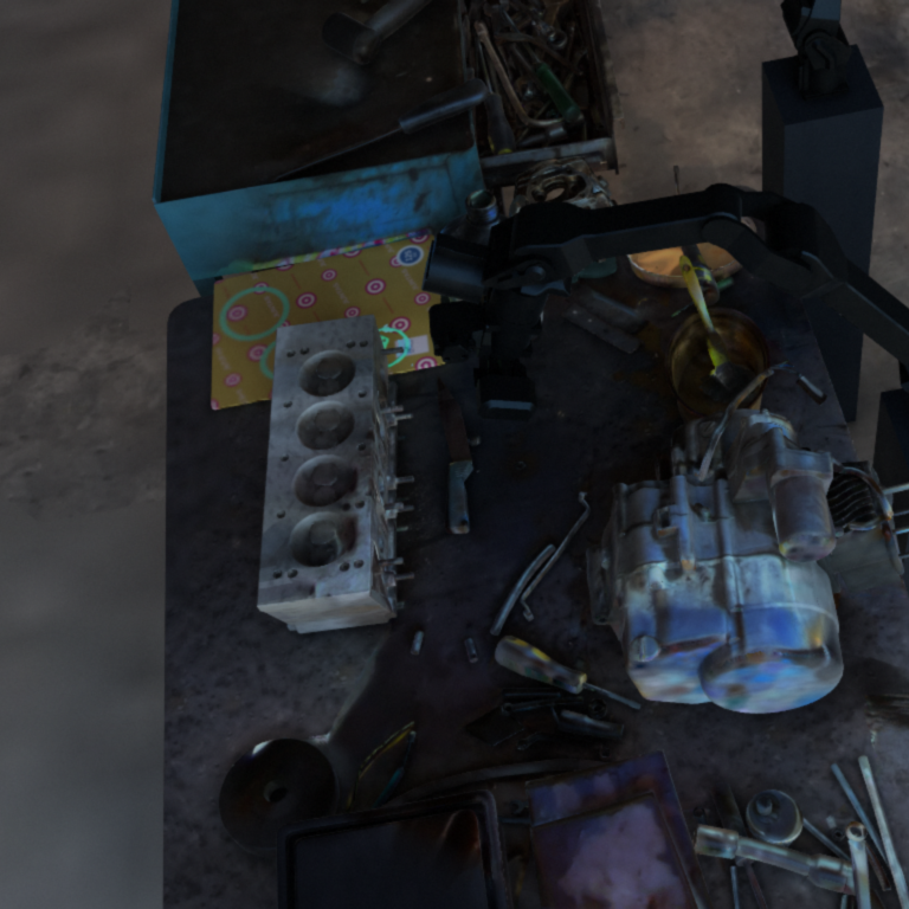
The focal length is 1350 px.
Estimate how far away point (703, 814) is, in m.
1.32
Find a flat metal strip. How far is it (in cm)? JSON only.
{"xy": [586, 322], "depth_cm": 170.4}
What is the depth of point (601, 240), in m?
1.32
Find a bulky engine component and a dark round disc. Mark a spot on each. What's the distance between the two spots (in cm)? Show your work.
Bulky engine component: at (703, 581), depth: about 129.0 cm
Dark round disc: at (276, 774), depth: about 137.9 cm
Difference across the image: about 47.3 cm
Depth difference = 137.9 - 129.0 = 8.9 cm
Straight-line distance = sqrt(difference across the image^2 + depth difference^2) = sqrt(47.3^2 + 8.9^2) = 48.1 cm
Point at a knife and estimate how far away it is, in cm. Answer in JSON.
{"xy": [456, 505], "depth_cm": 155.5}
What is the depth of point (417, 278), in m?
1.78
